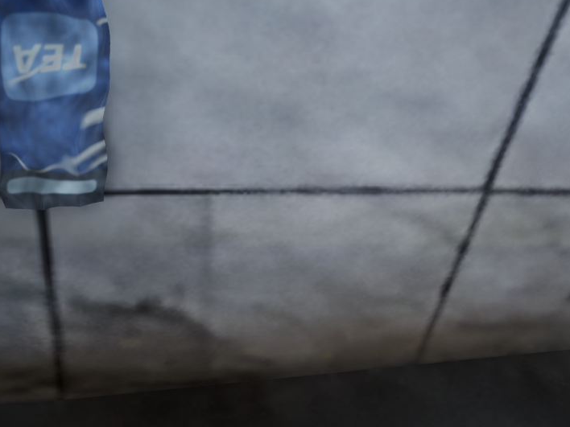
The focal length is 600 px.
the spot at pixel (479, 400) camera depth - 350 mm
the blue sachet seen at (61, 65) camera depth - 205 mm
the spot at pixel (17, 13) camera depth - 190 mm
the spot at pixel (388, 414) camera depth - 333 mm
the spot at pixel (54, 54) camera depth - 201 mm
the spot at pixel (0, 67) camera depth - 200 mm
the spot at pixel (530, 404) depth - 352 mm
